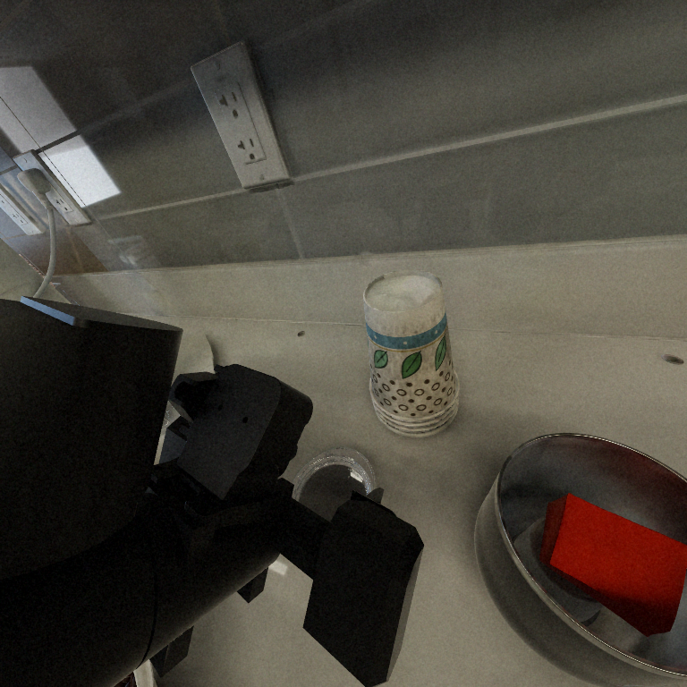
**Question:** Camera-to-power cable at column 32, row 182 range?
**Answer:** 45.4 cm.

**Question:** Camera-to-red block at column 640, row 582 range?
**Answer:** 11.3 cm.

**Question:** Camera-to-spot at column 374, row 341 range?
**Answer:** 22.7 cm.

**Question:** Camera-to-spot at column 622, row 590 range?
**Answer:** 11.5 cm.

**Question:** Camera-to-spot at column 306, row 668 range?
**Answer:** 18.0 cm.

